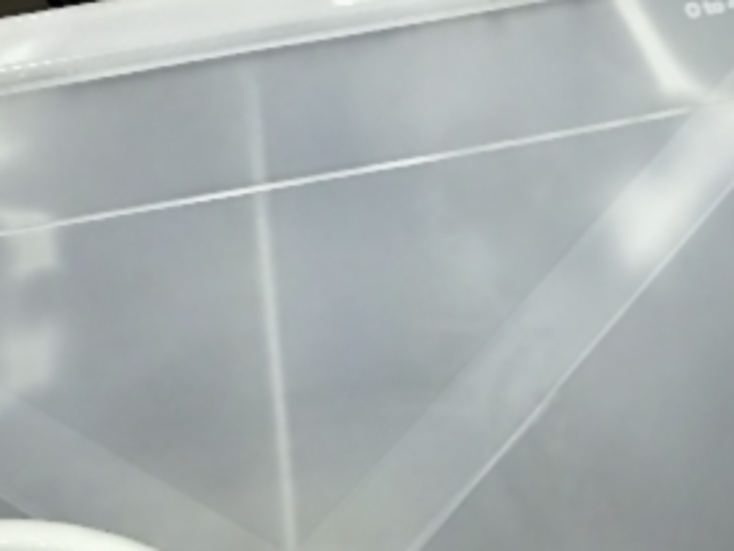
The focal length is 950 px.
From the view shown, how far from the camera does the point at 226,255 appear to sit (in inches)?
12.78

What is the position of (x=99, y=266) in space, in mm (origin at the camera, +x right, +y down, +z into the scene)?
(-89, -4, 328)

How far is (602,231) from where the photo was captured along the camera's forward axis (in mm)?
309

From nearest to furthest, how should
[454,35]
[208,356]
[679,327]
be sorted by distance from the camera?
[679,327] → [208,356] → [454,35]

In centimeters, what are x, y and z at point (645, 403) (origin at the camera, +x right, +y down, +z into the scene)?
(8.4, 3.9, 28.4)

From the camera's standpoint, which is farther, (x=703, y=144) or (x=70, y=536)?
(x=703, y=144)

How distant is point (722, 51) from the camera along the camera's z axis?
32.5cm

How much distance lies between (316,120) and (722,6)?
15.3 centimetres

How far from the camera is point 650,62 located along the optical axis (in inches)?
12.92

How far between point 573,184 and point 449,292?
2.24 inches

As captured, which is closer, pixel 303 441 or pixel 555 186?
pixel 303 441

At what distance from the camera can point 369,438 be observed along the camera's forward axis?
29.6 centimetres

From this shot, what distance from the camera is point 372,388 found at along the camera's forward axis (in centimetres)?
30.3

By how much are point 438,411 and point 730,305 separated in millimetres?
97

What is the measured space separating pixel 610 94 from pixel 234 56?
0.137 metres

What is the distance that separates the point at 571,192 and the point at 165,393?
14.7cm

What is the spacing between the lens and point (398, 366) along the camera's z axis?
0.999 ft

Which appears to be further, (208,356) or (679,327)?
(208,356)

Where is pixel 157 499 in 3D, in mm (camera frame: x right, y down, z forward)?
(-61, 66, 296)

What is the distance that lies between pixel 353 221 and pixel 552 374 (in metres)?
0.085

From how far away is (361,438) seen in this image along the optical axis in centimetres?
29.6

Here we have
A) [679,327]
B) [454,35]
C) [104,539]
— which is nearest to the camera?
[104,539]

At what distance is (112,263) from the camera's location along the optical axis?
32.8 cm
